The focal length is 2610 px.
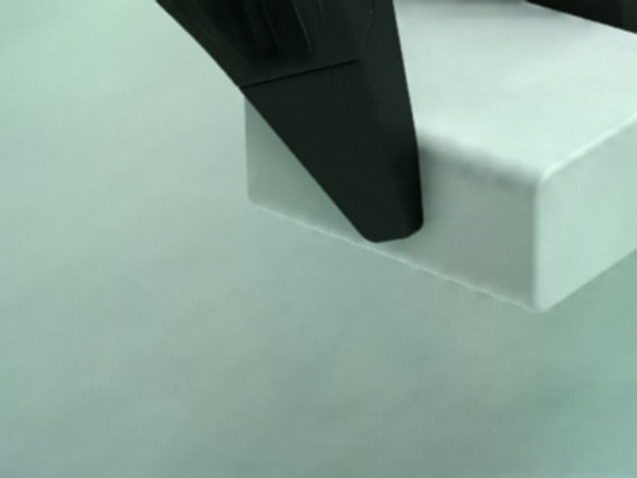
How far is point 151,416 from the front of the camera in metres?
0.558

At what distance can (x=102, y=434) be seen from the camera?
0.564 meters

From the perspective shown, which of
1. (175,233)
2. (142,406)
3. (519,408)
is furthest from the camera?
(175,233)

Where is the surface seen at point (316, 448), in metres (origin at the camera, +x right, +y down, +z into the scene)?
(0.000, 0.041, 0.517)

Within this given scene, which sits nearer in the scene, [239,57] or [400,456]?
[239,57]

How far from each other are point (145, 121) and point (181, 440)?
0.132 meters

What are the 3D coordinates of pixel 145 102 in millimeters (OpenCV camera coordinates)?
(-44, -35, 663)

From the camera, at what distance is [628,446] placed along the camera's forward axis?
0.465 metres

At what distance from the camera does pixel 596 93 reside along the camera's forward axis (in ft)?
1.425

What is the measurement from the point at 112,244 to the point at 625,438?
0.189 meters

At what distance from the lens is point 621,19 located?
0.461 meters

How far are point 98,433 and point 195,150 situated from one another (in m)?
0.093

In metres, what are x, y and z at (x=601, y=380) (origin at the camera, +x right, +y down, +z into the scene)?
(0.052, 0.026, 0.482)

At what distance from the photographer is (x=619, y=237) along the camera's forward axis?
43.3 centimetres

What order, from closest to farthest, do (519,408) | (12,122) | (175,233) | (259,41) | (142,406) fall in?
(259,41) → (519,408) → (142,406) → (175,233) → (12,122)

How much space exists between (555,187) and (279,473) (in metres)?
0.127

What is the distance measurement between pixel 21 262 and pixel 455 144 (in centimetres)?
24.1

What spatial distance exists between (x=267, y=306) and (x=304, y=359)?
2.6 cm

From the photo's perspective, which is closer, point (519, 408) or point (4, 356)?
point (519, 408)

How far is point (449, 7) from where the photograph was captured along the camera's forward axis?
46.7 centimetres

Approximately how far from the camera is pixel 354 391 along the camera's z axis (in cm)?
52.3

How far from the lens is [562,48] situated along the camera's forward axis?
451 mm
